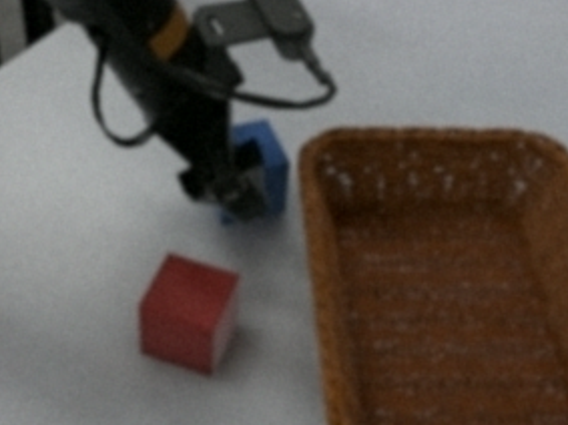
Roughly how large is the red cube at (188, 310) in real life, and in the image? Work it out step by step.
True span ≈ 6.5 cm
Edges: (170, 364), (205, 263)
Span in the image = √((205 − 170)² + (364 − 263)²) = 107 px
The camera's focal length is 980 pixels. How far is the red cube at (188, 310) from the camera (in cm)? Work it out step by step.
Depth = focal length × true span ÷ span in the image = 980 × 6.5 ÷ 107 = 59.5 cm
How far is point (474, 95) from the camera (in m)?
0.802
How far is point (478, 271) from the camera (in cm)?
64.7
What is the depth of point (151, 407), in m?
0.579
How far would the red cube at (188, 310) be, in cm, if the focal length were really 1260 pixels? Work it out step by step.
Depth = focal length × true span ÷ span in the image = 1260 × 6.5 ÷ 107 = 76.5 cm
